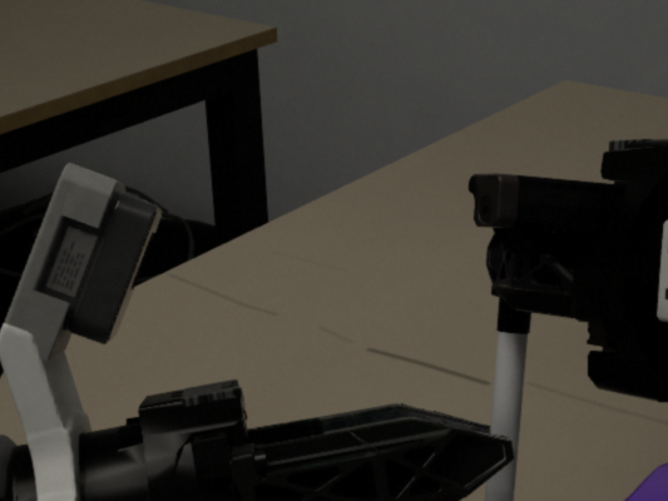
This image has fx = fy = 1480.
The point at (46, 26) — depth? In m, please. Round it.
Approximately 1.8 metres

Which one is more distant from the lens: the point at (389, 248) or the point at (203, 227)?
The point at (203, 227)

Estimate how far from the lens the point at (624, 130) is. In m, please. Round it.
Approximately 1.3 metres

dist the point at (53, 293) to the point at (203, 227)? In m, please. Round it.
Approximately 1.9 metres

